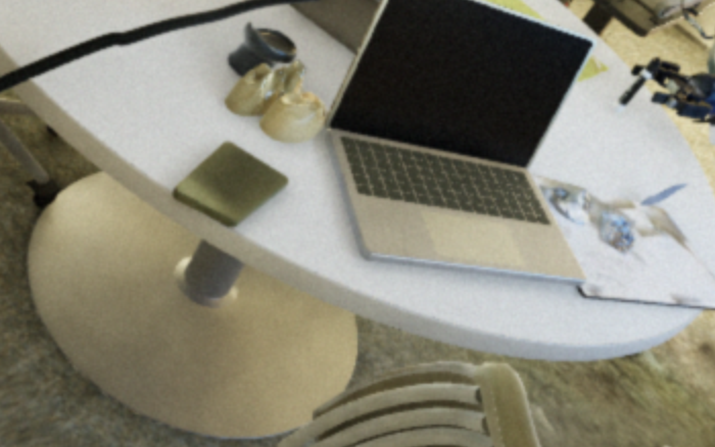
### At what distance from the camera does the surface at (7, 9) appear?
Approximately 929 millimetres

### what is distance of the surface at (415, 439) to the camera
Approximately 746 millimetres

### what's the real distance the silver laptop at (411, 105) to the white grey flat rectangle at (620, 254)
Approximately 357 millimetres

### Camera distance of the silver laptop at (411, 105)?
Approximately 1083 millimetres

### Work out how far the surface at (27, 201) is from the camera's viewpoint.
Approximately 1736 millimetres

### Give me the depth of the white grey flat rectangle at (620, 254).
Approximately 1186 millimetres

